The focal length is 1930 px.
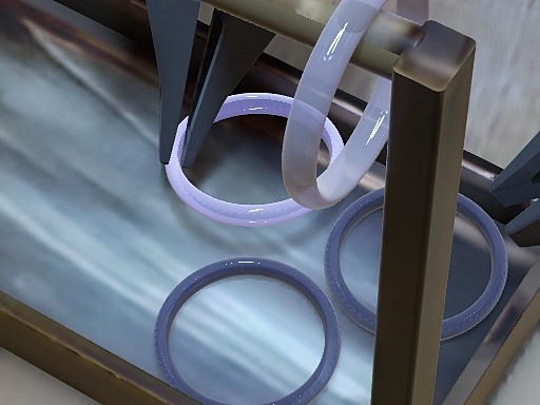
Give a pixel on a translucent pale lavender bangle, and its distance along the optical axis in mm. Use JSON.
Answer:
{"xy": [339, 29], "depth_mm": 476}

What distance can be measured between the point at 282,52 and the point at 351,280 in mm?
119

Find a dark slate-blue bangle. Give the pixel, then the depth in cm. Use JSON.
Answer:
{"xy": [211, 272], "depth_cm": 72.5}

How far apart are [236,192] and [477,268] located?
99mm

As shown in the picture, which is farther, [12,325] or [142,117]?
[142,117]

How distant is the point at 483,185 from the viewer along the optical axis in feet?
2.402

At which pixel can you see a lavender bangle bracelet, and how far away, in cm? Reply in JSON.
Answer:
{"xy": [261, 212], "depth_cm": 71.7}

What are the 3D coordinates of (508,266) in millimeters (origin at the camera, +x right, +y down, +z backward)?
(91, 24, -734)

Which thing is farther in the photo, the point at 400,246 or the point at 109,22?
the point at 109,22

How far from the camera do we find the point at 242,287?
73.0 centimetres

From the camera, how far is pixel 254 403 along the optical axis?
0.703 meters

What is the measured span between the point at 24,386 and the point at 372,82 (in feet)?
0.636

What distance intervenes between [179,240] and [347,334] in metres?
0.076

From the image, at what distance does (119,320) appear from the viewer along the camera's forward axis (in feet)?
2.373

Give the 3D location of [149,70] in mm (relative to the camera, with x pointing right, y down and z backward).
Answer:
(-49, -54, -789)

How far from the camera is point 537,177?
715 mm

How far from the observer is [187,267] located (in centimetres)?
73.6

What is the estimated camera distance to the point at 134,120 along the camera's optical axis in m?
0.775

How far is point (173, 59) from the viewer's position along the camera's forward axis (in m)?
0.704

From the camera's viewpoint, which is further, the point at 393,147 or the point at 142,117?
the point at 142,117
